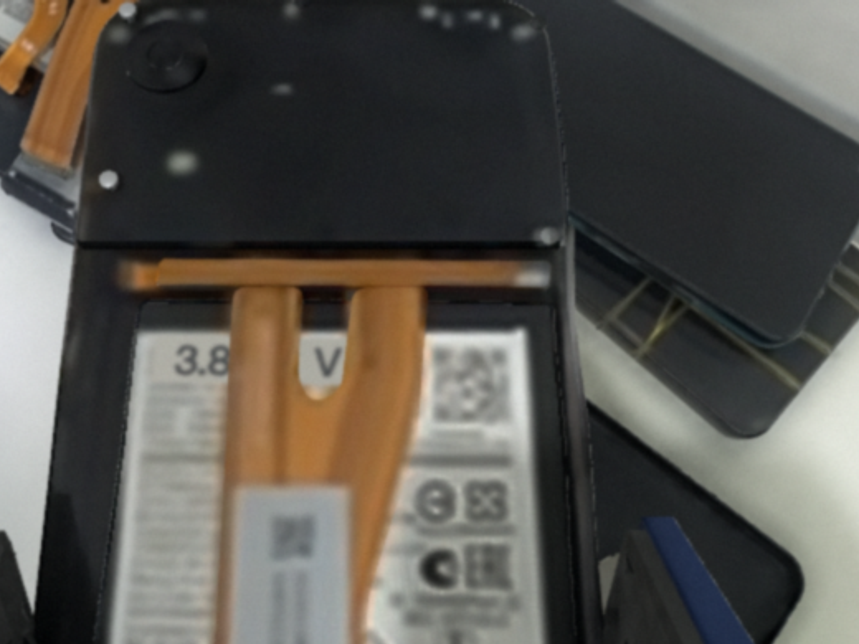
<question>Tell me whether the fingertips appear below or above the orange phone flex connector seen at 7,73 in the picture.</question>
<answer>In the picture, the fingertips are below the orange phone flex connector seen at 7,73.</answer>
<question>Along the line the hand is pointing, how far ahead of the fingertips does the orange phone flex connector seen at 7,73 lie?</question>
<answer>18.7cm ahead.</answer>
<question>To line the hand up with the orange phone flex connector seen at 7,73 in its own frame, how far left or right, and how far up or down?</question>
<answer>It's 10.8cm left and 3.5cm up in the gripper's frame.</answer>
